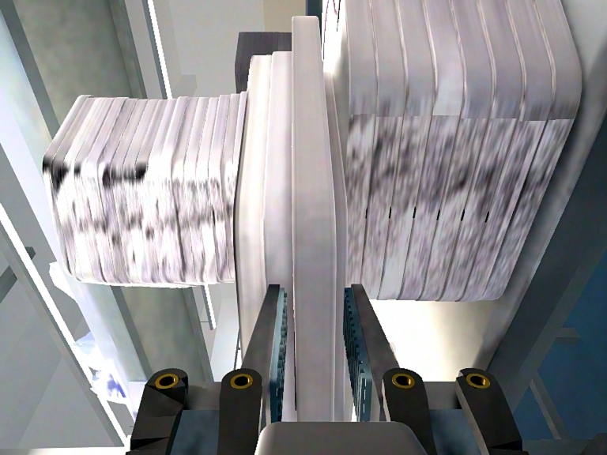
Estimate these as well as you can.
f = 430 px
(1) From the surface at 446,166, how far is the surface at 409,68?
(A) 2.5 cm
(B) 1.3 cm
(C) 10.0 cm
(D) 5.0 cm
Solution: D
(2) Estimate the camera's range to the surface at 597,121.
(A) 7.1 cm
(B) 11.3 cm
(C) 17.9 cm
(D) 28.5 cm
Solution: C
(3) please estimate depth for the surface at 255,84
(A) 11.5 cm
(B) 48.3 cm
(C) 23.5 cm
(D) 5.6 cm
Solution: C
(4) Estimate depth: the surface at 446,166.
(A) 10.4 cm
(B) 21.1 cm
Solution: B
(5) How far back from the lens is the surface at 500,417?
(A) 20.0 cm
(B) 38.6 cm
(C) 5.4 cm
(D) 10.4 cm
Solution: D
